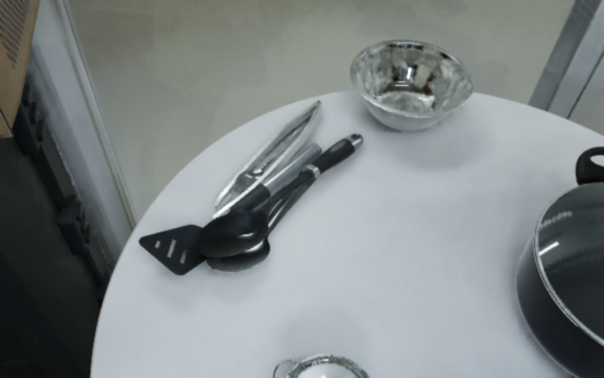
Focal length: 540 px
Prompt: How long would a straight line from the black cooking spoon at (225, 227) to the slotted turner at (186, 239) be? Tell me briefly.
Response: That's roughly 56 millimeters.

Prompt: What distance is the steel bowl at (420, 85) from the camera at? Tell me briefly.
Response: Depth: 955 millimeters.

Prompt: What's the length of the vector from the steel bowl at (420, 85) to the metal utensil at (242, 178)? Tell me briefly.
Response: approx 379 millimeters

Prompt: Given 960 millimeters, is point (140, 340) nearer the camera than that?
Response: yes

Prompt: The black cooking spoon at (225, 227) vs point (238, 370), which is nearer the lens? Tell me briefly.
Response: It's point (238, 370).

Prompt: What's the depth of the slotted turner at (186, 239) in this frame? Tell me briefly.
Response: Estimated at 711 millimeters.

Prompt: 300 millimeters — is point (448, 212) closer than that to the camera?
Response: no

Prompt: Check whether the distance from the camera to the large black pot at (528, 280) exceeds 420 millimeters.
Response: yes

